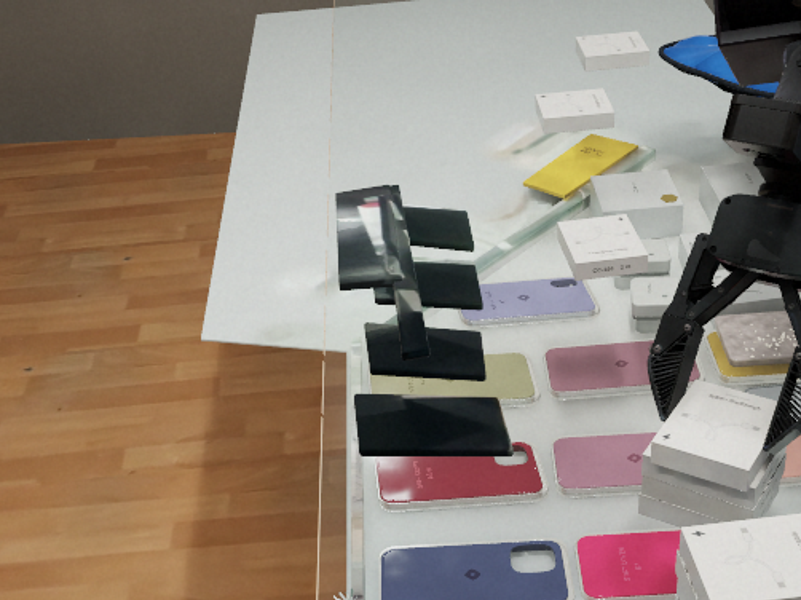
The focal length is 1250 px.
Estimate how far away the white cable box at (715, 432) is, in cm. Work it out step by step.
Physical size ≈ 6.7 cm
Edges: (668, 418), (762, 447)
Size in the image = √((762 − 668)² + (447 − 418)²) = 98 px
Depth = focal length × physical size ÷ size in the image = 1250 × 6.7 ÷ 98 = 85.5 cm
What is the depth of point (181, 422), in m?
2.64
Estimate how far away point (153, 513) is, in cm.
240.9
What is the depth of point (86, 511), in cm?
242.7
